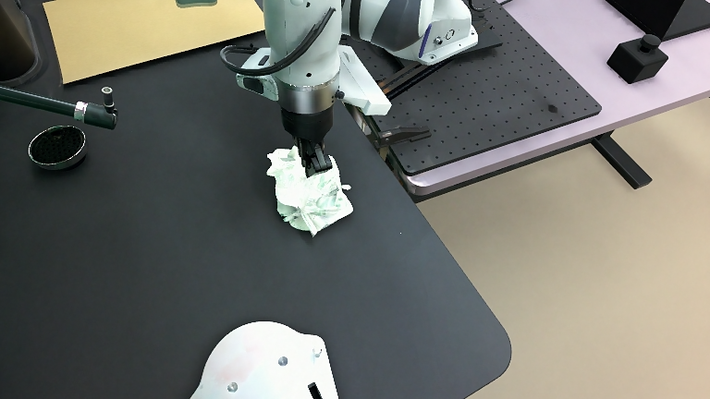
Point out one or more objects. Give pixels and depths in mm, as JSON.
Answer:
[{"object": "crumpled white cloth", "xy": [310, 206], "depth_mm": 714}, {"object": "round perforated disc", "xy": [48, 151], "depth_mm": 743}, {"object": "black button box", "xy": [632, 64], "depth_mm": 958}]

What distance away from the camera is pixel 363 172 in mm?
797

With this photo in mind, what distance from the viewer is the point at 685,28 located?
1.092 meters

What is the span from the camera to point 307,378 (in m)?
0.575

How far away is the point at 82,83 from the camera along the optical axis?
0.885 m

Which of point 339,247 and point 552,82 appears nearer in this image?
point 339,247

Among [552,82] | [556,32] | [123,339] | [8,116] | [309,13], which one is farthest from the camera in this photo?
[556,32]

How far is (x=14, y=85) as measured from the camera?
2.843ft

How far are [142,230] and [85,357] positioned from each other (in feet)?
0.661

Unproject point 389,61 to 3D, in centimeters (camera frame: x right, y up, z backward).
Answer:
(7.6, 30.4, -96.1)

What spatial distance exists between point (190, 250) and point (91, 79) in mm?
472

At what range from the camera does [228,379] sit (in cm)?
56.9

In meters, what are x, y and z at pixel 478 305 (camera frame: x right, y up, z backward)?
(0.188, -0.161, -0.666)

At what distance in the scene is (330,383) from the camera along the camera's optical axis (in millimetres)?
572

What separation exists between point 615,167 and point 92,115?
181.5cm

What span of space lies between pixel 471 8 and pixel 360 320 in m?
0.806

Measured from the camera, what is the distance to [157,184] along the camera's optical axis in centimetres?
75.9

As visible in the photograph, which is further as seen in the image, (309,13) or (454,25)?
(454,25)
